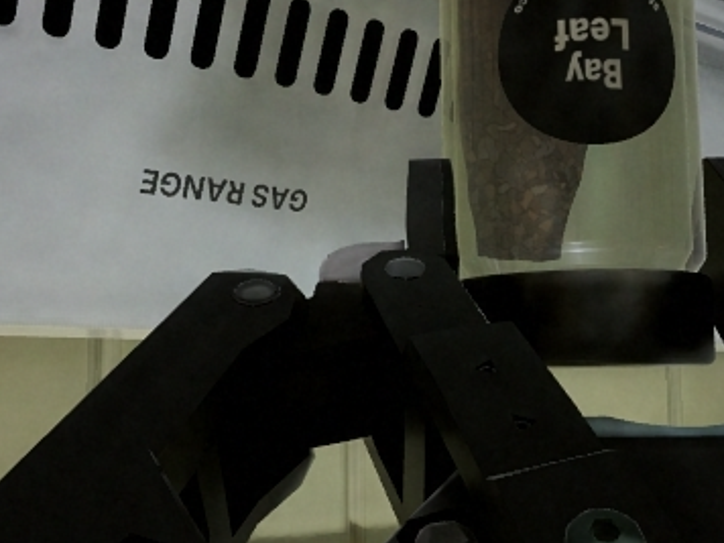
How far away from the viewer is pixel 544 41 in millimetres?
147

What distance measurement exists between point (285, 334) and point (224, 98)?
12.3 cm

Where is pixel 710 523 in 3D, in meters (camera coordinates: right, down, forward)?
(0.031, 0.022, 0.087)

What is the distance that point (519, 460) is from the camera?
0.282 feet

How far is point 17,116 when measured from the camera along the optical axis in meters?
0.203

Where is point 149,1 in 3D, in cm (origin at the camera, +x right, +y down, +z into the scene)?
(-4.5, -5.7, 21.0)

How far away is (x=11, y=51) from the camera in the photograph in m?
0.199

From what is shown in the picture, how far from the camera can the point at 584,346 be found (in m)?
0.141

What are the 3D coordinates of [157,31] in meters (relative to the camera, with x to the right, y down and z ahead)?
(-0.044, -0.051, 0.213)

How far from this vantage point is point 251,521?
11.9 cm

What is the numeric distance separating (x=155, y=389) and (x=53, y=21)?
12.3cm

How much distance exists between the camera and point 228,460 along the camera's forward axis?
127 millimetres

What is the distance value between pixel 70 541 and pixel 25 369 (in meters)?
0.197

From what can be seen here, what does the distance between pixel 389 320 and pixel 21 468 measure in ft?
0.141

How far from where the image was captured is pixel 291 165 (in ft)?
0.797

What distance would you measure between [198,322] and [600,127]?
2.66 inches

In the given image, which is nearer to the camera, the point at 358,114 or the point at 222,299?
the point at 222,299

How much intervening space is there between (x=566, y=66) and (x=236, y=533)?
0.268ft

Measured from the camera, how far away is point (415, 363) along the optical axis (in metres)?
0.101
